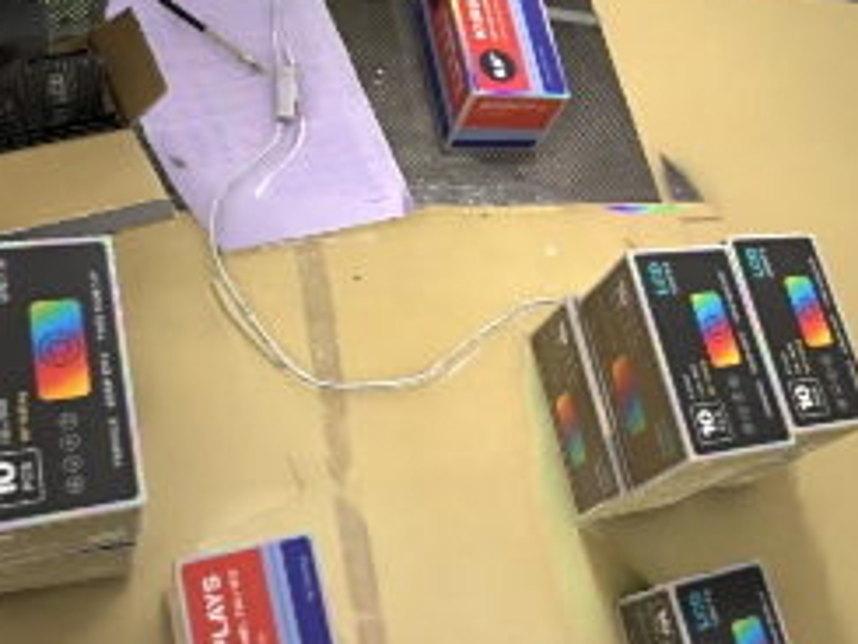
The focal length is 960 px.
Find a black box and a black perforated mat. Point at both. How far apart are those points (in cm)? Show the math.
Black box: pixel (54, 362), depth ≈ 55.8 cm
Black perforated mat: pixel (611, 173), depth ≈ 103.1 cm
Offset in the image plane ≈ 40.2 cm
Depth offset = 103.1 - 55.8 = 47.3 cm
Distance = sqrt(offset in the image plane^2 + depth offset^2) = sqrt(40.2^2 + 47.3^2) = 62.1 cm
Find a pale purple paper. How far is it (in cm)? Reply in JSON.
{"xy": [313, 169], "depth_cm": 89.4}
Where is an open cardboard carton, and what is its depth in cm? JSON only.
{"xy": [92, 176], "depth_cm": 70.0}
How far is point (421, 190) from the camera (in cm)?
93.1
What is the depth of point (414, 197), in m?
0.925
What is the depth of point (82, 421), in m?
0.550
